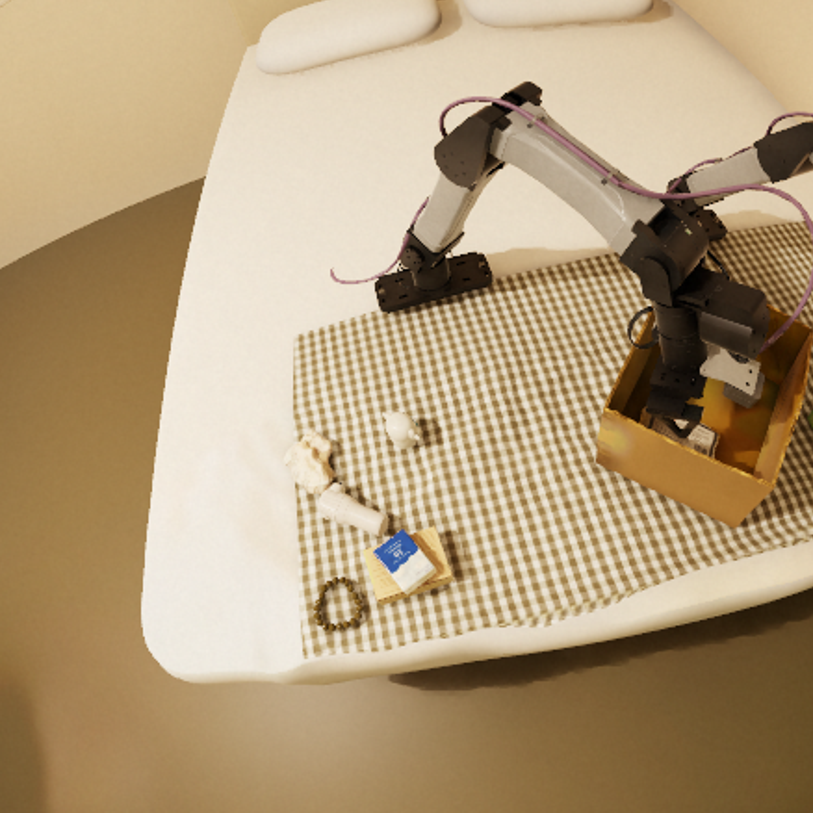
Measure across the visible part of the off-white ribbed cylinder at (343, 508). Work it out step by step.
True size ≈ 10.4 cm
Edge pixels: (323, 493), (380, 535)
Size in the image = √((380 - 323)² + (535 - 493)²) = 71 px
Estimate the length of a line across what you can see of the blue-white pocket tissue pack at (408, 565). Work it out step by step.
True size ≈ 7.3 cm
Edge pixels: (388, 540), (422, 582)
Size in the image = √((422 - 388)² + (582 - 540)²) = 54 px
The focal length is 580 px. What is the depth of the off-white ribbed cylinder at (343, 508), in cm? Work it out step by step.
Distance = focal length × true size / size in the image = 580 × 10.4 / 71 = 85.0 cm
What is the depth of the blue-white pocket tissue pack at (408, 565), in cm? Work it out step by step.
Distance = focal length × true size / size in the image = 580 × 7.3 / 54 = 78.4 cm
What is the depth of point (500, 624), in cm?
73.3
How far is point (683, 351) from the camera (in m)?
0.604
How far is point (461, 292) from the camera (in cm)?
95.2
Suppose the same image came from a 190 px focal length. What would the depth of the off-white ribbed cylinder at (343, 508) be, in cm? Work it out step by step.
Distance = focal length × true size / size in the image = 190 × 10.4 / 71 = 27.8 cm
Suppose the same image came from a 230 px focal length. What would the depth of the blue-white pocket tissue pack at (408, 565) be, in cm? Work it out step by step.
Distance = focal length × true size / size in the image = 230 × 7.3 / 54 = 31.1 cm
